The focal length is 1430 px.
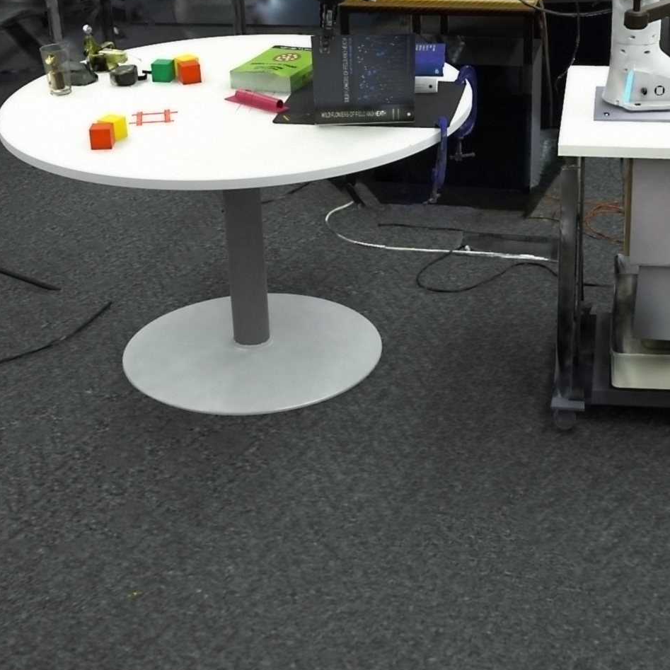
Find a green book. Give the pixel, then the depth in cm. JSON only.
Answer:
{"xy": [284, 66], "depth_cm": 368.1}

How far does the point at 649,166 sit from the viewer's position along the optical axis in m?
3.189

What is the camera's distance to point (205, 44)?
13.448 ft

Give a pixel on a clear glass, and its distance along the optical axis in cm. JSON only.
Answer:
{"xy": [56, 77], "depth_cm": 367.9}

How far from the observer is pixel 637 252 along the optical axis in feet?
10.777

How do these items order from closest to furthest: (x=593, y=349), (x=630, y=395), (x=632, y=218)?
(x=632, y=218), (x=630, y=395), (x=593, y=349)

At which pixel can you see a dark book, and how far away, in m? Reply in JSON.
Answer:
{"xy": [343, 84], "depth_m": 3.324}

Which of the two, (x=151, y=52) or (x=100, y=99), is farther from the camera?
(x=151, y=52)

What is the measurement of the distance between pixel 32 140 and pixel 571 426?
147.1cm

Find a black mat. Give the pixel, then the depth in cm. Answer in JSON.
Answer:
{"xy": [448, 90], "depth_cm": 360.9}

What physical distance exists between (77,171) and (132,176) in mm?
143

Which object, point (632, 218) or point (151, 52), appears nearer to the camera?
point (632, 218)

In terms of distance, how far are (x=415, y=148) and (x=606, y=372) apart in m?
0.779

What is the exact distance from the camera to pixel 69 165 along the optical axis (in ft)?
10.588

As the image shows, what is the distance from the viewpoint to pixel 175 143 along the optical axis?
131.28 inches

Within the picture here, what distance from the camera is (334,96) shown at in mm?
3351

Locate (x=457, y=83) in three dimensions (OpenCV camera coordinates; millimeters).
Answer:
(313, -644, 3651)

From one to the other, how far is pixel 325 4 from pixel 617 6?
0.680 m

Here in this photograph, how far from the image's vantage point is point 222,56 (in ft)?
13.076

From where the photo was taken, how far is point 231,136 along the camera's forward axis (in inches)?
132.29

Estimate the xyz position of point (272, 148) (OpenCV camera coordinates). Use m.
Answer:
(-0.143, -0.426, 3.273)
